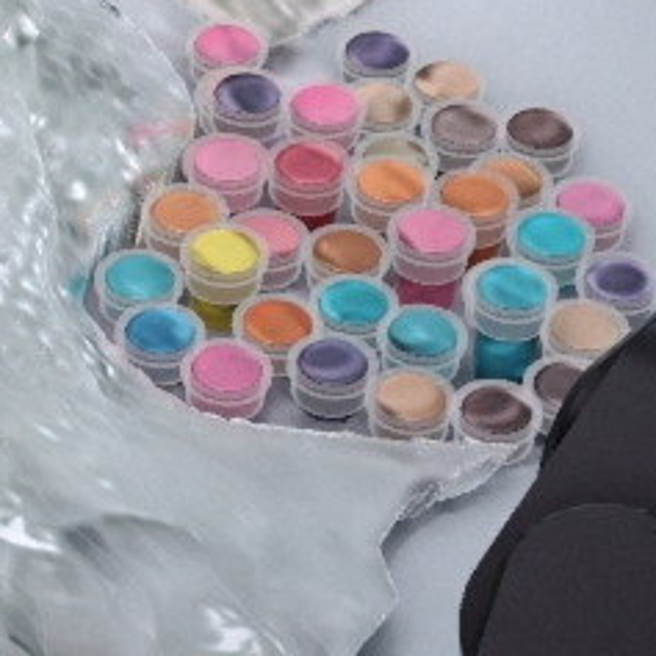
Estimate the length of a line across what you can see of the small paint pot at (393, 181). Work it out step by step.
Real size: about 2.5 cm
Edge pixels: (354, 216), (417, 161)
Apparent size = sqrt((417 - 354)^2 + (216 - 161)^2) = 84 px
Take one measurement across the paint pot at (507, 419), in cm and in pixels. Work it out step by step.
Real size: about 2.5 cm
Edge pixels: (454, 397), (533, 435)
Apparent size = sqrt((533 - 454)^2 + (435 - 397)^2) = 88 px
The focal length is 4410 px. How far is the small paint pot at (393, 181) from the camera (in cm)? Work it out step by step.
Distance = focal length * real size / apparent size = 4410 * 2.5 / 84 = 131.2 cm
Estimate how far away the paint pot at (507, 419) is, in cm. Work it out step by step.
Distance = focal length * real size / apparent size = 4410 * 2.5 / 88 = 125.3 cm
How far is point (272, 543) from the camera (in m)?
1.149
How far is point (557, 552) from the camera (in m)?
0.853
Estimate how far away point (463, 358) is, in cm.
123.6
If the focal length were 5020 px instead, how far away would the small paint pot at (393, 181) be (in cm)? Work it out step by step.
Distance = focal length * real size / apparent size = 5020 * 2.5 / 84 = 149.4 cm
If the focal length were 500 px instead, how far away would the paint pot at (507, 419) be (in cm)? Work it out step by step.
Distance = focal length * real size / apparent size = 500 * 2.5 / 88 = 14.2 cm
